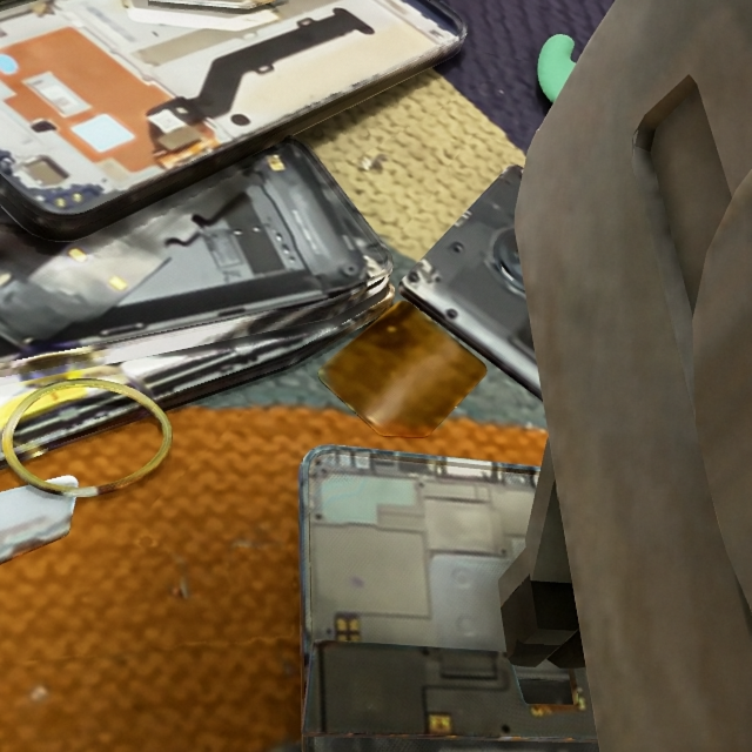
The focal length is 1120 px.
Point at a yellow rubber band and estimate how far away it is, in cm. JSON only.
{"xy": [6, 448], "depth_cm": 22.3}
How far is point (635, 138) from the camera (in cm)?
14.4
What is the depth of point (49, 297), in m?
0.242
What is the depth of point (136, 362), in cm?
24.6
